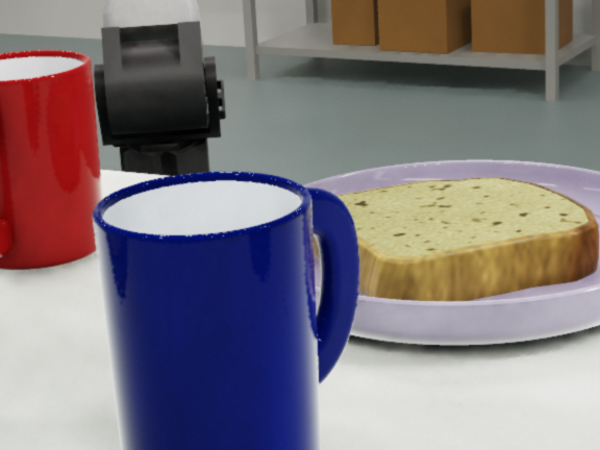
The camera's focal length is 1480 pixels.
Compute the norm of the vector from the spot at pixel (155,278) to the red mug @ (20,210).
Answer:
0.266 m
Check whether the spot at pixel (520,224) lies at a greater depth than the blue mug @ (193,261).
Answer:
yep
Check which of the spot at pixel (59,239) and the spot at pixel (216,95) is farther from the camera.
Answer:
the spot at pixel (216,95)
